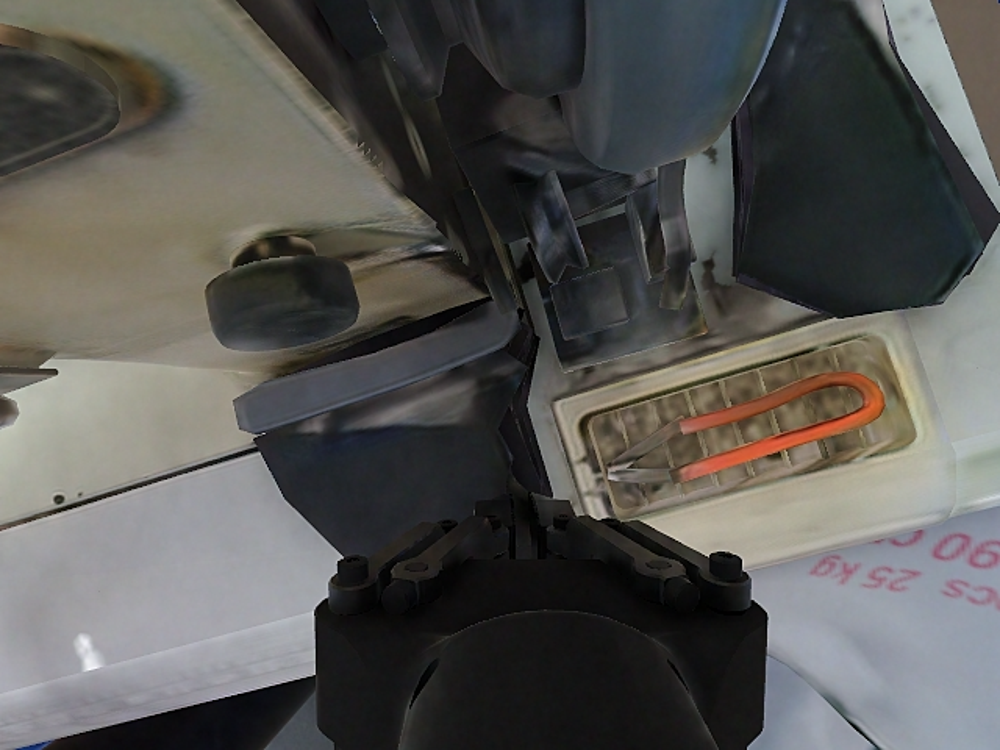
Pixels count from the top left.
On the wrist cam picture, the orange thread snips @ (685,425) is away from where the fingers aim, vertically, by 3 centimeters up.
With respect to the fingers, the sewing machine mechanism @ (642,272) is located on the right.
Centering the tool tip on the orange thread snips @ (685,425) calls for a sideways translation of 7 centimeters right.
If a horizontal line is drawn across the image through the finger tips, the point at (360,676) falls below it.
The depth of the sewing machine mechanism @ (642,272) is 24 centimeters.
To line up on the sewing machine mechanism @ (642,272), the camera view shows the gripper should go up.
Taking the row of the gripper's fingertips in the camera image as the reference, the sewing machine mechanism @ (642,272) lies above it.
